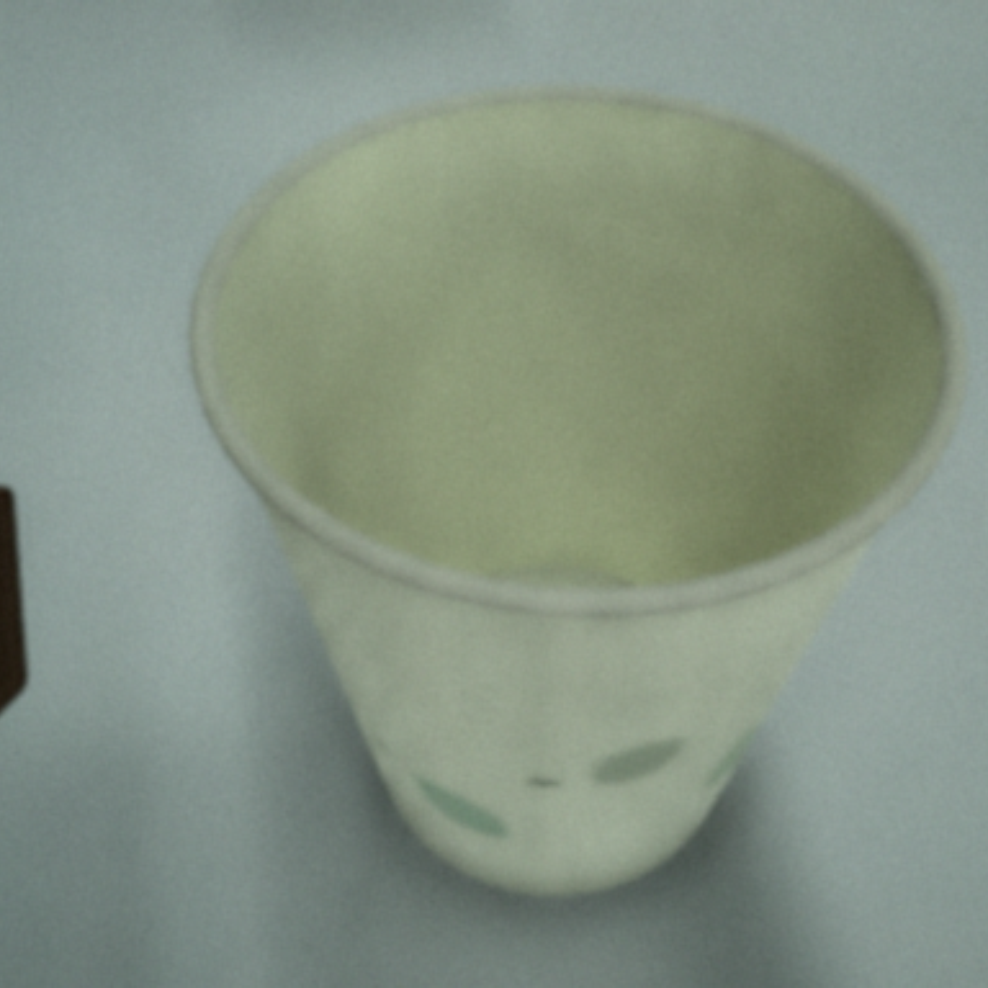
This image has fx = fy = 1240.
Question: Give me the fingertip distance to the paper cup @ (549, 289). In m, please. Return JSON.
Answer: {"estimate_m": 0.084}

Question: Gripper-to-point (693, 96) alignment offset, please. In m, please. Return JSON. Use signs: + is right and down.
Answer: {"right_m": 0.025, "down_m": -0.038}

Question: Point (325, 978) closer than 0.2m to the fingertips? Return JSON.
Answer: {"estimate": true}

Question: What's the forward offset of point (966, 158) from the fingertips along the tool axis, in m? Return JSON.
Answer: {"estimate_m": 0.216}

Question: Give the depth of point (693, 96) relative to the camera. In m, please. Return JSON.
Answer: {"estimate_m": 0.294}

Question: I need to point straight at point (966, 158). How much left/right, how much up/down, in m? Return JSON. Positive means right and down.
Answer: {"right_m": 0.086, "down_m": -0.025}

